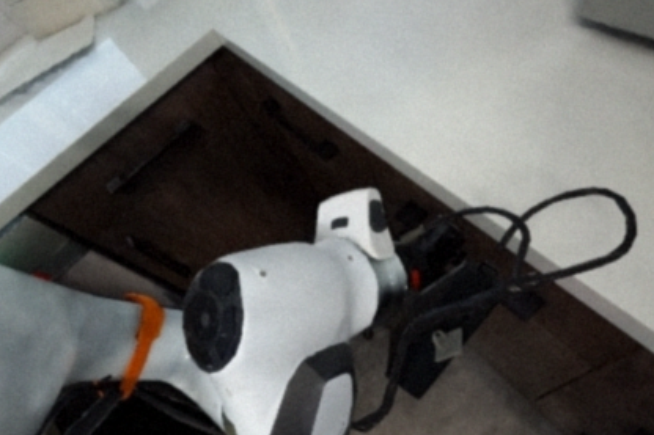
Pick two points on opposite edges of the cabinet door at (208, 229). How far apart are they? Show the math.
True span ≈ 45.4 cm
Edges: (156, 274), (281, 168)
Span in pixels = √((281 - 156)² + (274 - 168)²) = 164 px
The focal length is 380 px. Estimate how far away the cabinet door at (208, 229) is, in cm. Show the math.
Depth = focal length × true span / span in pixels = 380 × 45.4 / 164 = 105.2 cm
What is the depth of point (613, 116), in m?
0.404
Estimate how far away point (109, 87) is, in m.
0.760
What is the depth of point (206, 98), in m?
0.831
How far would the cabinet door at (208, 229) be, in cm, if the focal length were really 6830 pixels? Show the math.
Depth = focal length × true span / span in pixels = 6830 × 45.4 / 164 = 1890.7 cm
